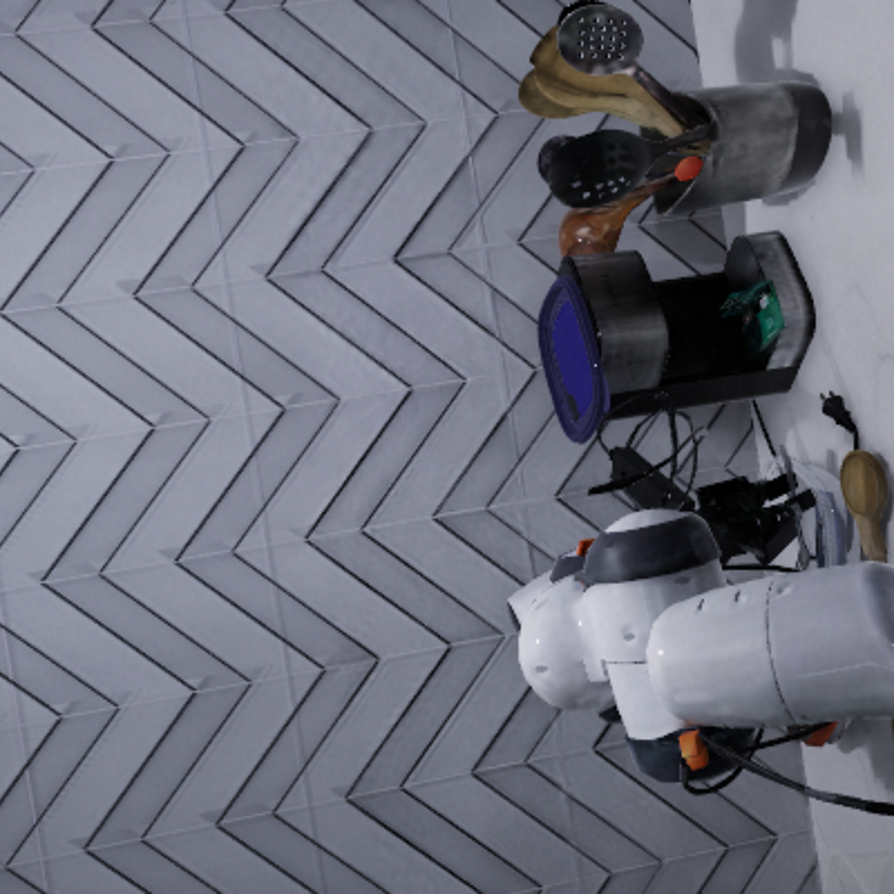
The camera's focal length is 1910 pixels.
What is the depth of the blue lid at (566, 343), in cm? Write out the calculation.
Real size ≈ 17.2 cm
Endpoints: (551, 286), (591, 437)
Size in the image = √((591 − 551)² + (437 − 286)²) = 156 px
Distance = focal length × real size / size in the image = 1910 × 17.2 / 156 = 210.6 cm
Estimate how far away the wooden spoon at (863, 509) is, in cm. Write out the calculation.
Real size ≈ 10.9 cm
Endpoints: (863, 451), (863, 552)
Size in the image = 552 − 451 = 101 px
Distance = focal length × real size / size in the image = 1910 × 10.9 / 101 = 206.1 cm
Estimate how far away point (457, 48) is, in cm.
219.1
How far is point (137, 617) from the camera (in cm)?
211.0
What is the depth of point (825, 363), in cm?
205.1
